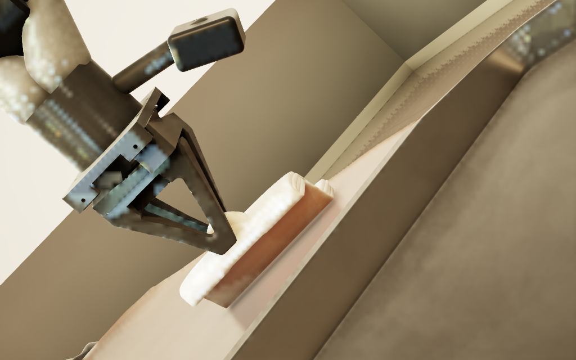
distance from the point at (354, 257) to the point at (540, 221), in cm? Answer: 12.5 cm.
what depth is the point at (540, 221) at
(in cm) Answer: 26.3 cm.
distance from camera to the point at (354, 257), in cm? Answer: 37.8 cm.
